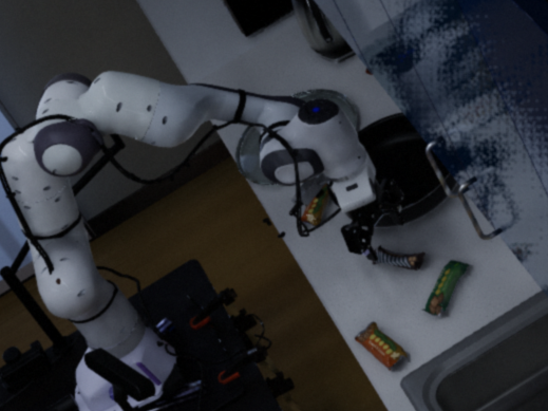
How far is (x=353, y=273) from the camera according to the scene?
3336 mm

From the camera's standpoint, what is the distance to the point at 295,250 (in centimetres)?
344.8

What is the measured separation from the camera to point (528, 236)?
6.980ft

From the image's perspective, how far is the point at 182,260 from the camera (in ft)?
16.235

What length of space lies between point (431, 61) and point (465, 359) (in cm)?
113.0

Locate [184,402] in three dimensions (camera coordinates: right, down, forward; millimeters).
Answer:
(-176, 384, 3423)

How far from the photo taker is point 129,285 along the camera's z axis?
4969mm

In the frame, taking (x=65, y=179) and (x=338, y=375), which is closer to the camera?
(x=65, y=179)

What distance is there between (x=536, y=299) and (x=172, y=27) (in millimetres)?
1427

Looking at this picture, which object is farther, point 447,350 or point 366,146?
point 366,146

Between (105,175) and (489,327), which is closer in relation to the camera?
(489,327)

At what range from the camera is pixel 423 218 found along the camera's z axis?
11.017 feet

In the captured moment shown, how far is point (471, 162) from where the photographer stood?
2.234 meters

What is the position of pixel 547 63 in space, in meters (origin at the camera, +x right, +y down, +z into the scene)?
(0.219, -0.113, 1.402)

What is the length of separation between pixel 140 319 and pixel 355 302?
1.413ft

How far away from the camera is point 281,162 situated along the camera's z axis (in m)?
3.059

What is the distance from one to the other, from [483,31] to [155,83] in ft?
4.862
